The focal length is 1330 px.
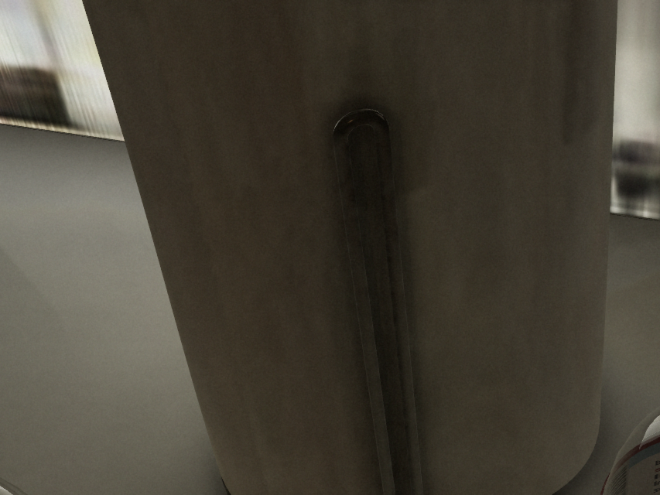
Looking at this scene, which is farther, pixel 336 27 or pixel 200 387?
pixel 200 387

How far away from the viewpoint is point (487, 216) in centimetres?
40.9

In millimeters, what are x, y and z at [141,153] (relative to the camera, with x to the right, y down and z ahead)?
(-57, -29, 406)

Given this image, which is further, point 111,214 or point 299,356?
point 111,214

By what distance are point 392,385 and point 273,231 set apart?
8.5 cm

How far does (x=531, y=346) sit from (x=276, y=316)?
0.305ft

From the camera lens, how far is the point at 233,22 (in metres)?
0.342

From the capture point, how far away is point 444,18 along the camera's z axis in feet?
1.168

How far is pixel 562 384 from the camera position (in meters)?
0.480

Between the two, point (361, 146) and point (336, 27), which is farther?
point (361, 146)

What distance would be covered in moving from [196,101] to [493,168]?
9.2cm

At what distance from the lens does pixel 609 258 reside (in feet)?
2.078

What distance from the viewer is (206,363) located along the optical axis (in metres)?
0.470

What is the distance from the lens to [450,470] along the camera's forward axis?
0.498m

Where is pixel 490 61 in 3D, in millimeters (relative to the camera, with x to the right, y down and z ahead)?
(44, -52, 368)

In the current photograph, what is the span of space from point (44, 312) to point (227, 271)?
0.262 metres

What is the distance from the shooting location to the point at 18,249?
687 millimetres

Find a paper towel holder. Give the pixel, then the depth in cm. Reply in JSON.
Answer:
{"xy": [340, 148], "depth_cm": 35.8}
